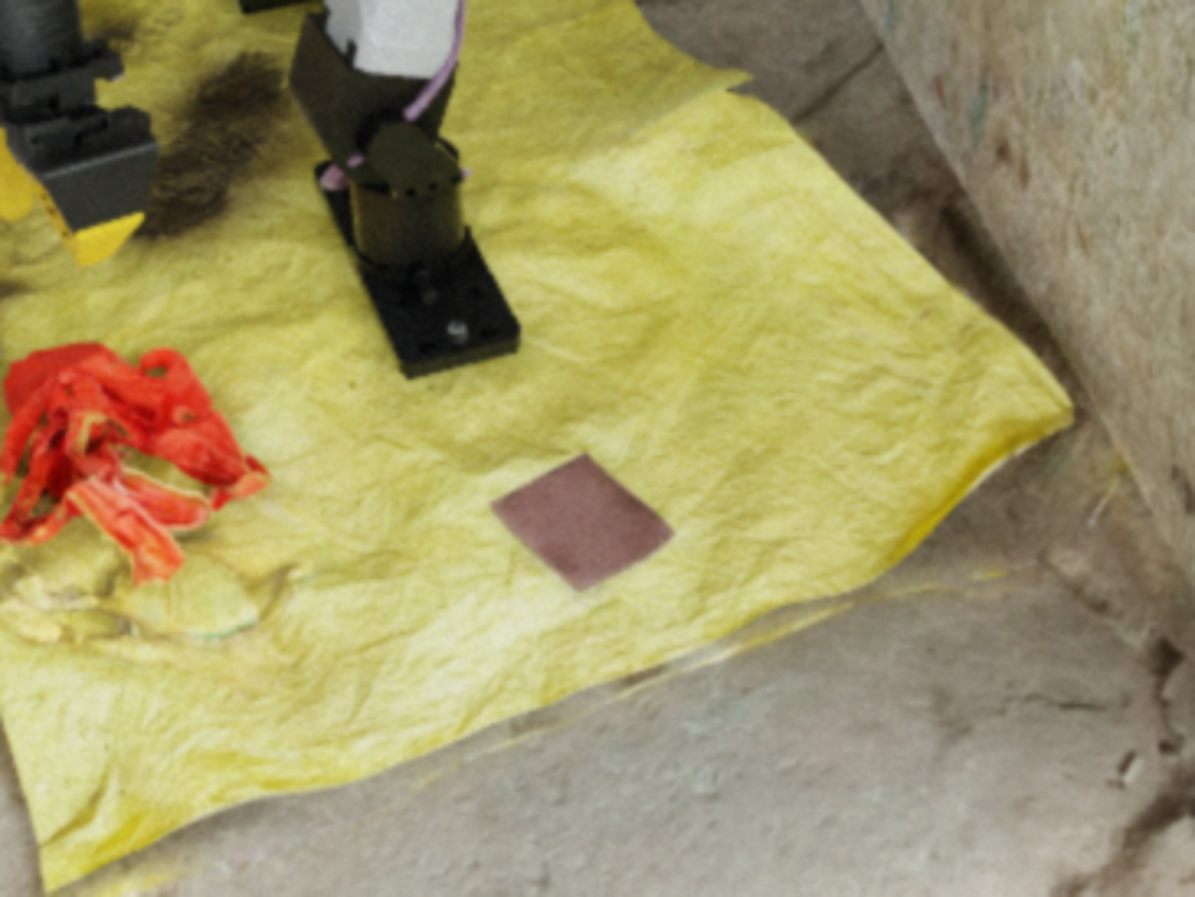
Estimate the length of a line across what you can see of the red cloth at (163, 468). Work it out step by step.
Physical size: about 14.6 cm
Endpoints: (0, 456), (270, 476)
Apparent size = sqrt((270 - 0)^2 + (476 - 456)^2) = 271 px
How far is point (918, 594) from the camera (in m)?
0.914
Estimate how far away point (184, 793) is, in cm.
81.5
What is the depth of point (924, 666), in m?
0.881
